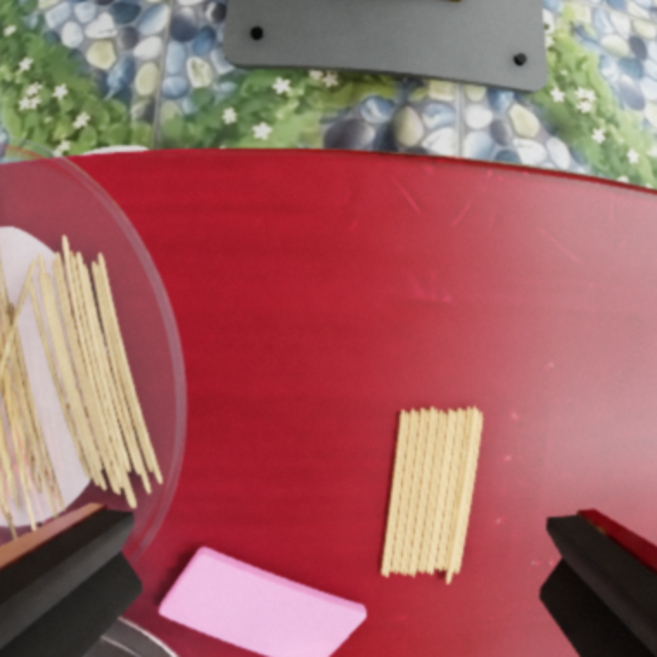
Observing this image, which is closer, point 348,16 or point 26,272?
point 26,272

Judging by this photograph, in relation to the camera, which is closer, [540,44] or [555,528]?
[555,528]

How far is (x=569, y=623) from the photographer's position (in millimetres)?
80

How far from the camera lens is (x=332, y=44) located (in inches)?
23.56

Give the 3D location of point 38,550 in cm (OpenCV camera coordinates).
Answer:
(-5.3, 4.0, 7.8)

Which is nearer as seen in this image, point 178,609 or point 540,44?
point 178,609

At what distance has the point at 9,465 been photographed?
0.138 m

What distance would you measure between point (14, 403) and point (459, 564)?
153mm

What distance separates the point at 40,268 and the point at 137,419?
5.4 centimetres

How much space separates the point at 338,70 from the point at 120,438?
1.969 feet

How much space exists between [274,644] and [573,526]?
11.1cm

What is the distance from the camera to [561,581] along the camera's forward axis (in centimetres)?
9.2

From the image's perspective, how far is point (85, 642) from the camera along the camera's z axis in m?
0.076

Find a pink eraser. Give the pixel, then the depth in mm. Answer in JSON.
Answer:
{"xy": [286, 619], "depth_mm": 149}

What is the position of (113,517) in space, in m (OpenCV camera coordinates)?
(-0.047, 0.040, 0.100)

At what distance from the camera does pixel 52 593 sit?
0.072 meters

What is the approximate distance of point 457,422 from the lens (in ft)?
0.496

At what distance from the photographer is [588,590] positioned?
0.081 metres
